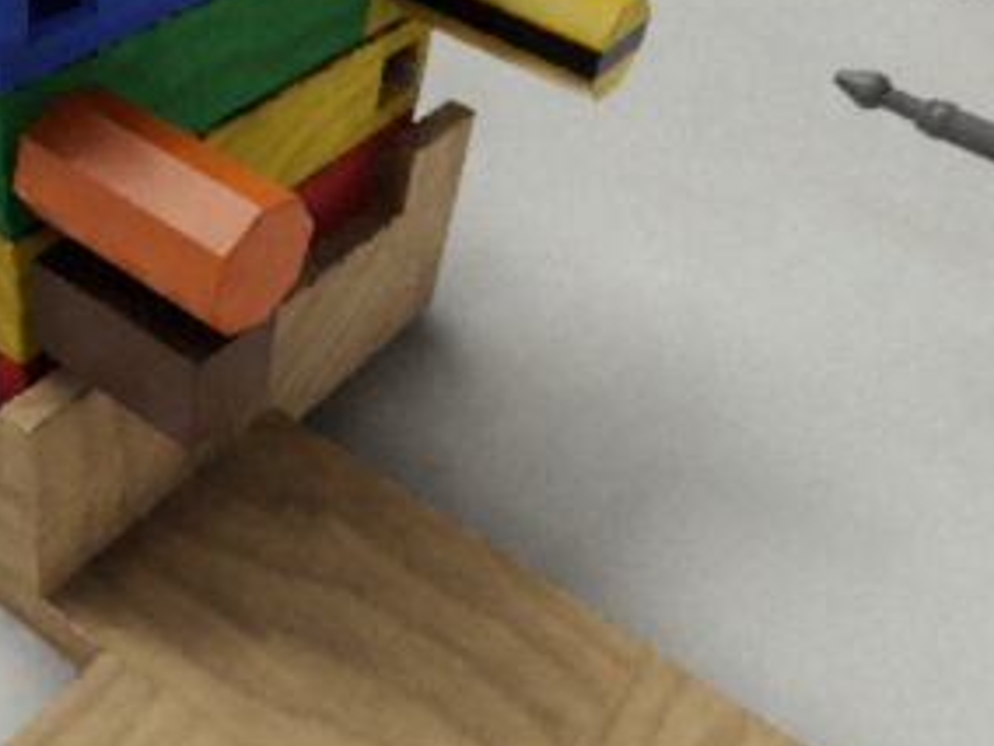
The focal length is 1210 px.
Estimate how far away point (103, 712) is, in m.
0.118
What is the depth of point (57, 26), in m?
0.096
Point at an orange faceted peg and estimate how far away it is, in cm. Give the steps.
Location: (138, 222)
Opposite edges: (35, 121), (290, 283)
Apparent span = sqrt((290 - 35)^2 + (283 - 121)^2) = 302 px
True span: about 2.4 cm
Depth = focal length * true span / apparent span = 1210 * 2.4 / 302 = 9.6 cm
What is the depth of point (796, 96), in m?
0.246
